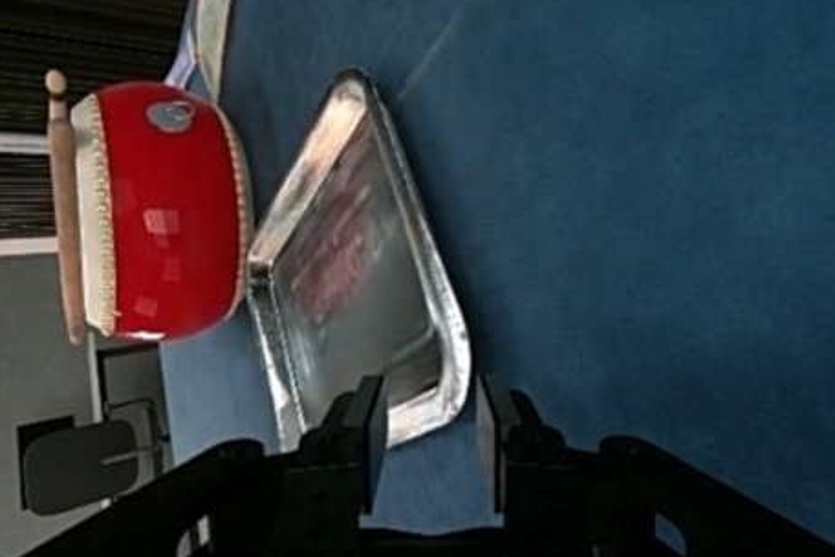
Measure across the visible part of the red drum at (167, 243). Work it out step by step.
Physical size ≈ 21.8 cm
Edge pixels: (157, 82), (174, 340)
Size in the image = √((174 − 157)² + (340 − 82)²) = 259 px
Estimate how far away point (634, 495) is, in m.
0.095
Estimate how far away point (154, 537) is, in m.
0.081
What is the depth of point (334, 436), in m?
0.108
